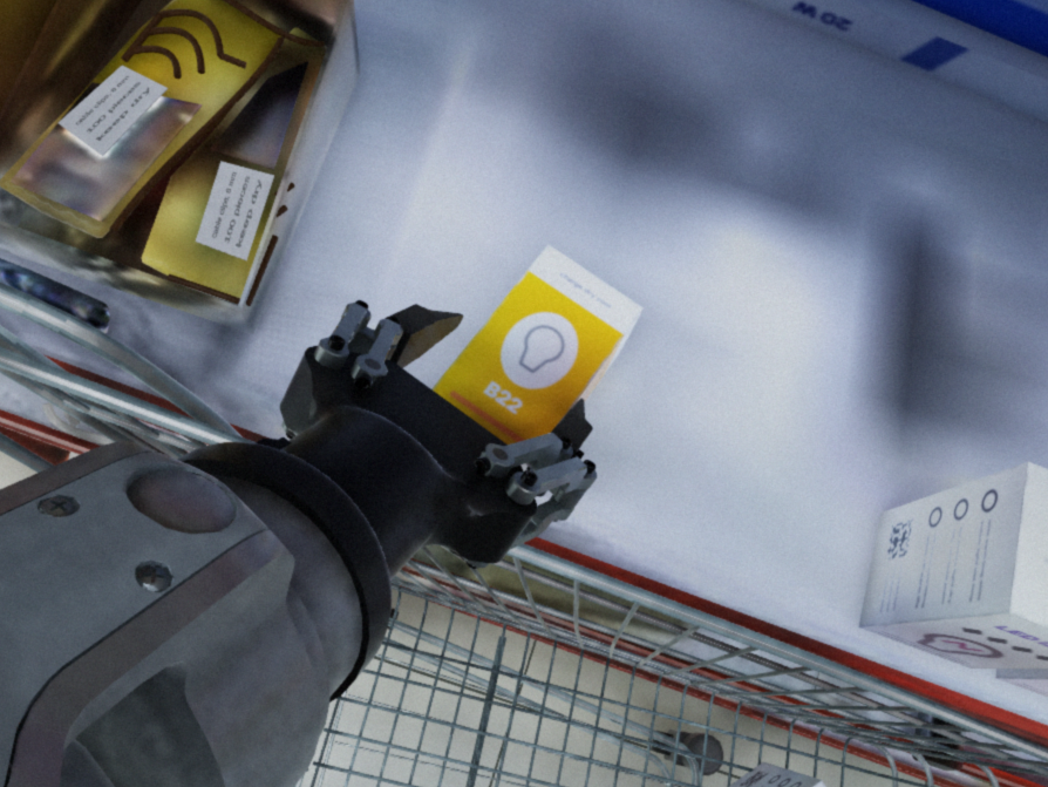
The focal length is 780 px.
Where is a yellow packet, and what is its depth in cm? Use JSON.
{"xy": [225, 46], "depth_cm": 42.7}
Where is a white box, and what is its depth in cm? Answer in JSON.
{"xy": [1025, 577], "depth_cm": 31.1}
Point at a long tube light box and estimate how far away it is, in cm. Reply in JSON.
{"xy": [843, 6], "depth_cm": 51.8}
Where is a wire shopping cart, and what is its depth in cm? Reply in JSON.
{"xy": [693, 754], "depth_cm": 63.9}
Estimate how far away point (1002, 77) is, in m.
0.528
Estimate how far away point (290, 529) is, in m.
0.167
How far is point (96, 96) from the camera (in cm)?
39.4
